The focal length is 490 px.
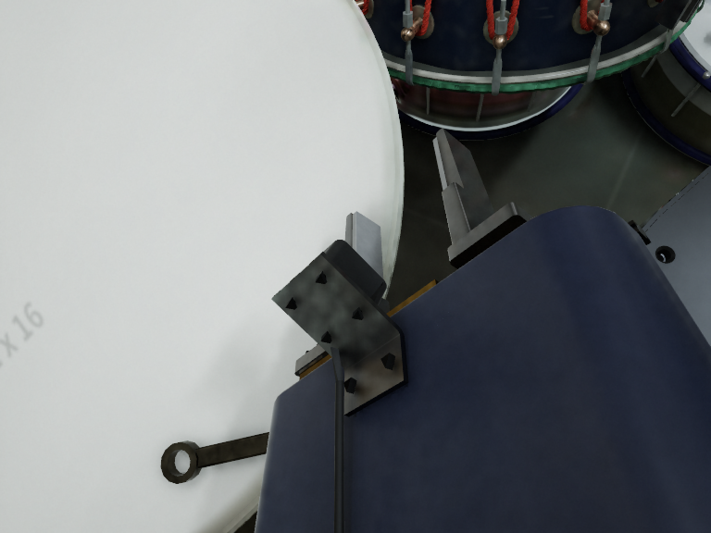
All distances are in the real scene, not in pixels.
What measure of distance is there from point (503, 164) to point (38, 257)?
2.230 feet

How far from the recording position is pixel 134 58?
360 millimetres

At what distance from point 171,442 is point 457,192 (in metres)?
0.22

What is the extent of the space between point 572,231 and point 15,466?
34.1cm

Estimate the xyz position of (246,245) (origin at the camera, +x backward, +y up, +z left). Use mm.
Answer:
(-307, 13, 68)

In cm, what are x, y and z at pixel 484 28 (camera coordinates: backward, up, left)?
(-46.3, 22.3, -12.1)

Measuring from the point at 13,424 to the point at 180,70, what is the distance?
25.7 cm

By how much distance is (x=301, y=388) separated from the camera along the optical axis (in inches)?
7.55

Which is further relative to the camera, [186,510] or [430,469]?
[186,510]

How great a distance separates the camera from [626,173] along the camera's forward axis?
78.0 centimetres

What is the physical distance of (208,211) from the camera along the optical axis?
31.8cm

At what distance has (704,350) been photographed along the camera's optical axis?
0.341 ft

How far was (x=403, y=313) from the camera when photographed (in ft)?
0.53

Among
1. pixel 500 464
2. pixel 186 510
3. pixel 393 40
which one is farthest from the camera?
pixel 393 40

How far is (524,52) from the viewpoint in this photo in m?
0.47

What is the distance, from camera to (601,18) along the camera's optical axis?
43.0 cm

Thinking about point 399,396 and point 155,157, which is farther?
point 155,157

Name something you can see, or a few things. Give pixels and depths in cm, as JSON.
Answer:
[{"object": "metal wrench", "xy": [259, 448], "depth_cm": 27.0}]
